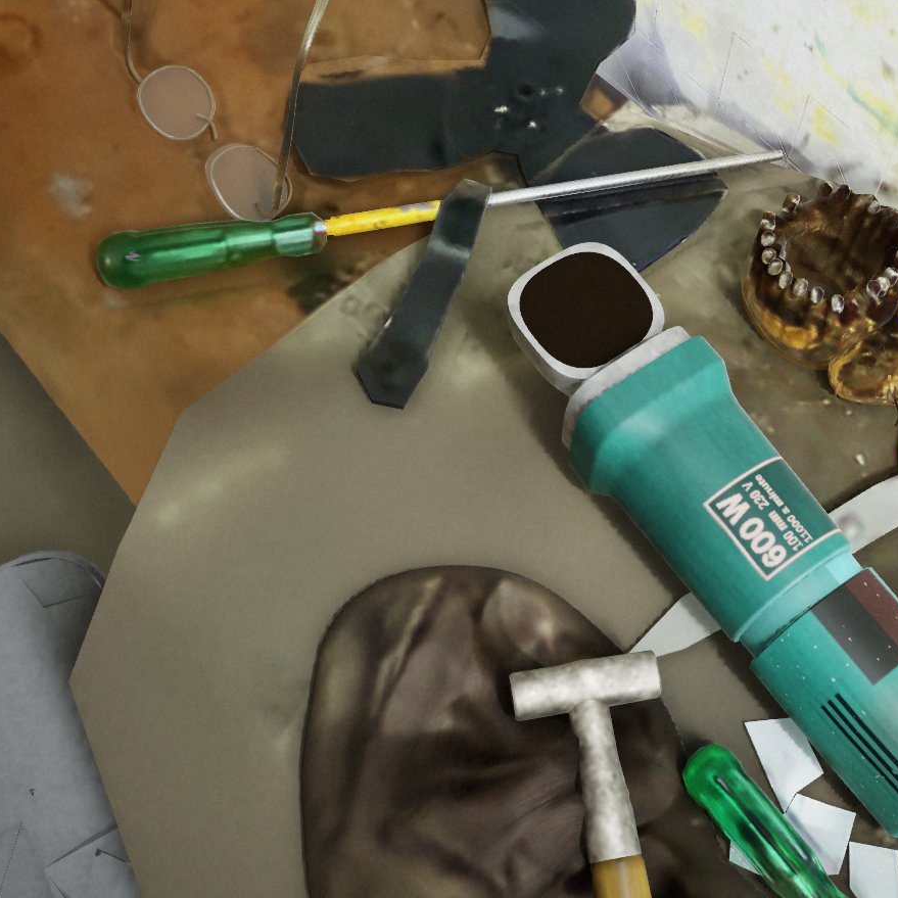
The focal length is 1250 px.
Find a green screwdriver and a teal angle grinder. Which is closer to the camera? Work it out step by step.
Green screwdriver: pixel (147, 257), depth ≈ 62.1 cm
Teal angle grinder: pixel (683, 485), depth ≈ 52.7 cm
Depths: 52.7 < 62.1
Closer to the camera: teal angle grinder
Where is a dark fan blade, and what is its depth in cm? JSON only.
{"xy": [529, 109], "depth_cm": 70.0}
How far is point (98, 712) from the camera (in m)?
0.57
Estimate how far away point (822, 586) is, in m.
0.51
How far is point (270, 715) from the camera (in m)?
0.55
